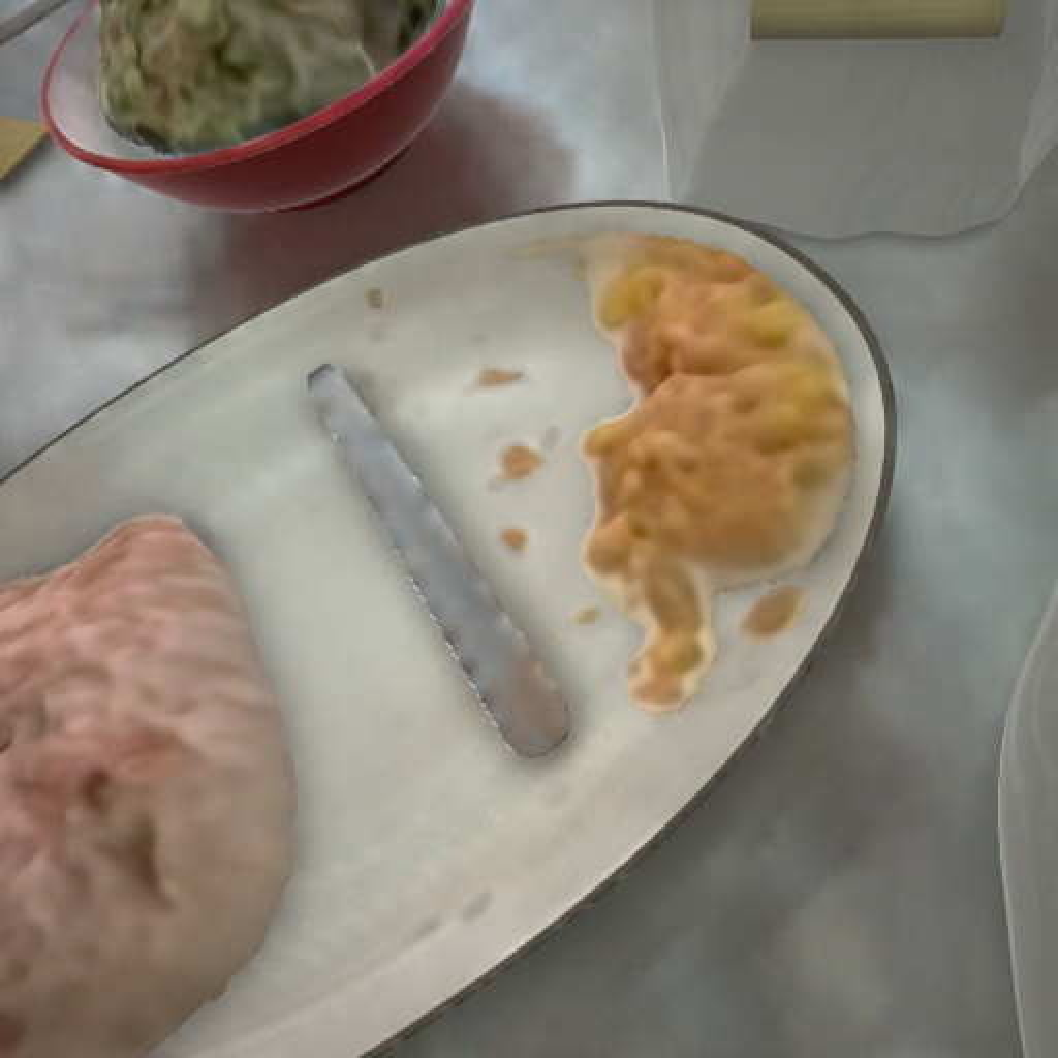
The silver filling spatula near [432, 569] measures 1.6 centimeters across.
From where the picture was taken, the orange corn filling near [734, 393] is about 19.9 centimeters away.
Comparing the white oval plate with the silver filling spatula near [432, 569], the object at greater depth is the silver filling spatula.
